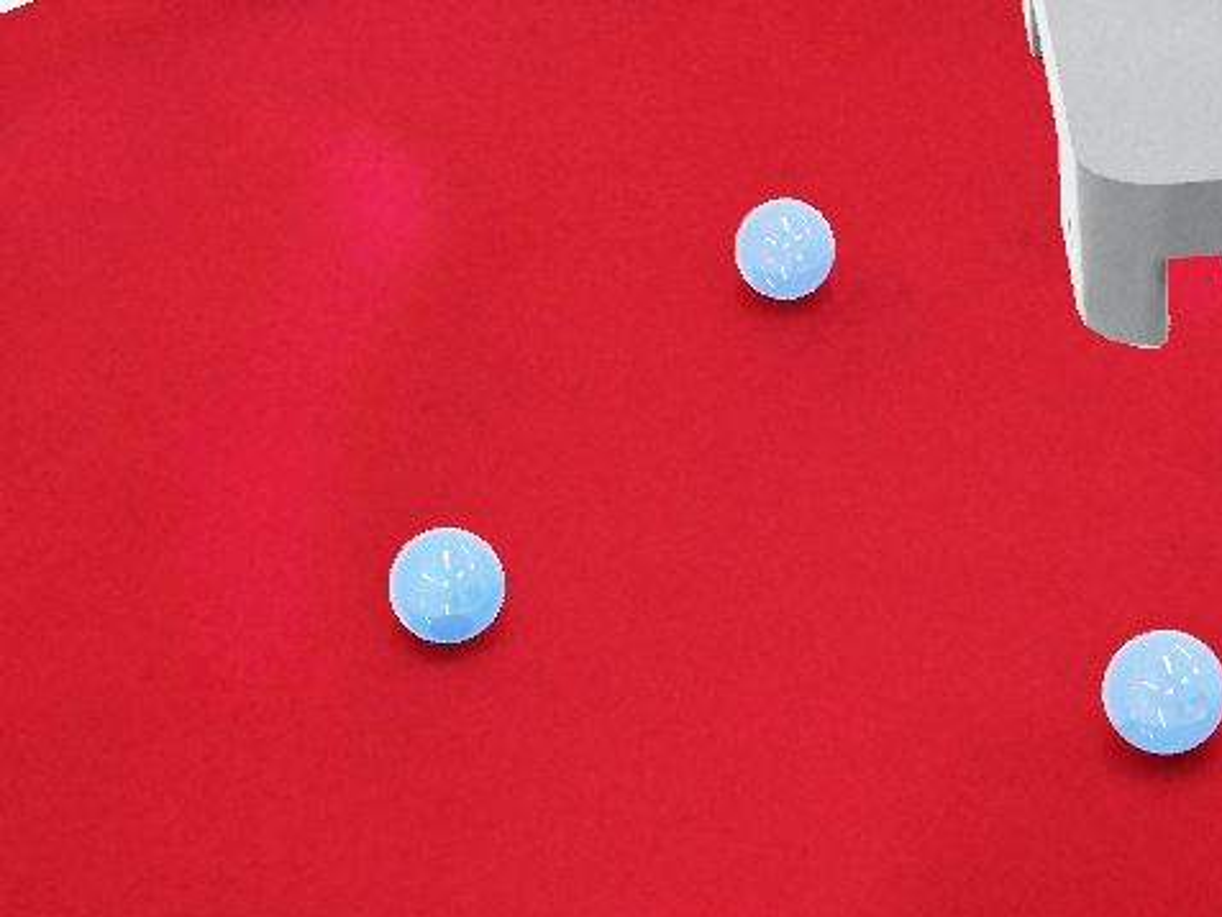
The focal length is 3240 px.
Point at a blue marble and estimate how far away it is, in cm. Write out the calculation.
Pixel: (459, 600)
Edge pixels: (407, 545), (486, 624)
Apparent size = √((486 - 407)² + (624 - 545)²) = 112 px
Actual size ≈ 1.3 cm
Distance from the camera = focal length · actual size / apparent size = 3240 · 1.3 / 112 = 37.6 cm
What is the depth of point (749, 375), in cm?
43.0
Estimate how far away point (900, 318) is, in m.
0.439
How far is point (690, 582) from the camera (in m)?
0.392
